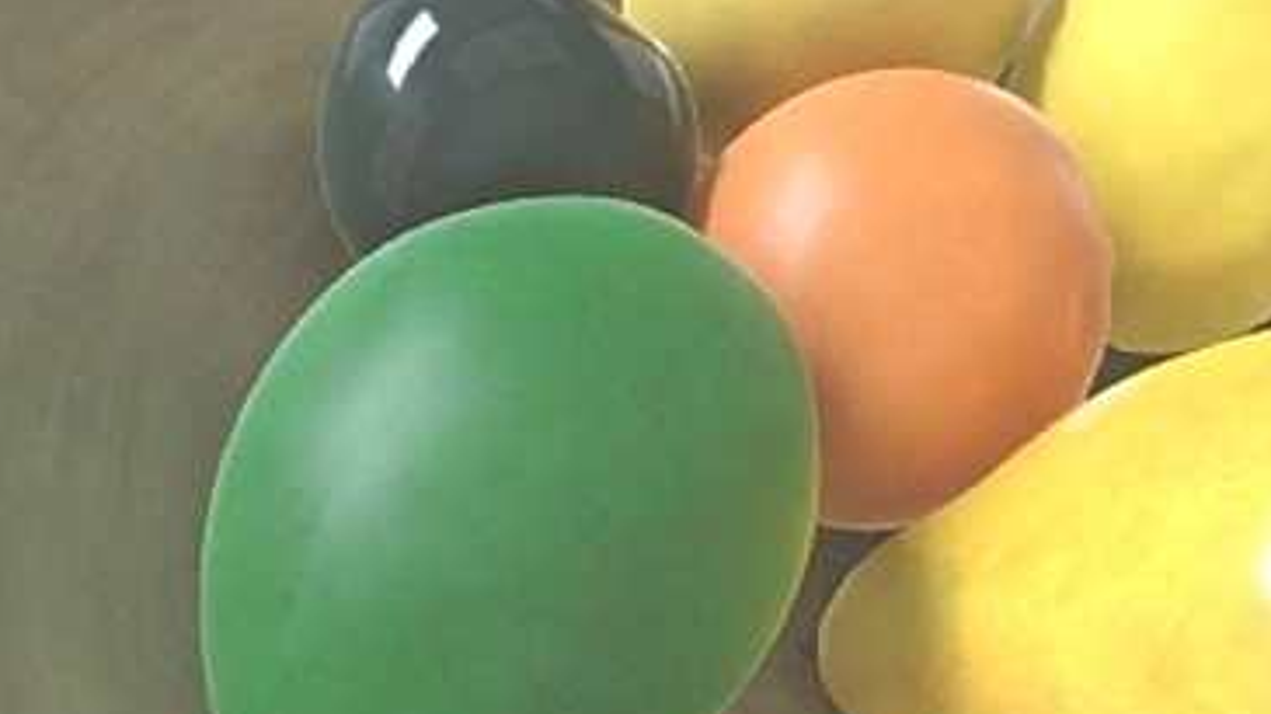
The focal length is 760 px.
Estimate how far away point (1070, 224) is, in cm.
10.5
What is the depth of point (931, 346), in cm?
10.1
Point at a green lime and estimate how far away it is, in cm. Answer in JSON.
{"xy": [391, 513], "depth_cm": 6.2}
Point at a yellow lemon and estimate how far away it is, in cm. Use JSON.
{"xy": [1269, 154], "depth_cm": 11.6}
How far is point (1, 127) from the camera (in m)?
0.104
